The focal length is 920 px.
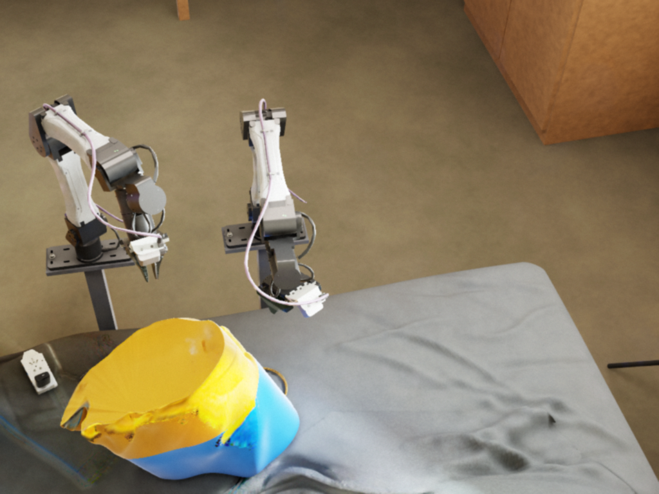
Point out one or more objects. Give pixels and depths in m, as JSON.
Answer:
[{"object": "white power strip", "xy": [37, 365], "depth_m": 2.149}]

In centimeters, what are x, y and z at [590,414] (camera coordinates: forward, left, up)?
(214.1, -60.9, -39.1)

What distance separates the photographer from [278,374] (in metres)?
2.170

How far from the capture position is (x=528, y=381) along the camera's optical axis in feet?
7.175

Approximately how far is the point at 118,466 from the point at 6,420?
0.286 m

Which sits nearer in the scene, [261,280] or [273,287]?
[273,287]

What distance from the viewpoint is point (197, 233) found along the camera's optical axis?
10.222 ft

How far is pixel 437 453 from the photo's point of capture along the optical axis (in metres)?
2.004

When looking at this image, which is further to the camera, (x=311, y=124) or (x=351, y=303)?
(x=311, y=124)

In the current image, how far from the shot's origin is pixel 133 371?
1.798 meters

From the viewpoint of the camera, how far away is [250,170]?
3324 mm

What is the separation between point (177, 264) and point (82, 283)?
307 millimetres

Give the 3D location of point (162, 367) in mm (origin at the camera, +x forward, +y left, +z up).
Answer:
(1783, 325, -235)

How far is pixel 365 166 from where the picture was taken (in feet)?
11.015

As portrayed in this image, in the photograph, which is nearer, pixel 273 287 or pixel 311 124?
pixel 273 287

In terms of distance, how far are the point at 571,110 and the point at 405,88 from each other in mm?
672

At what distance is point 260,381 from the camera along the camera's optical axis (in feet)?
6.169

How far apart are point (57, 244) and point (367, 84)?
1378 mm
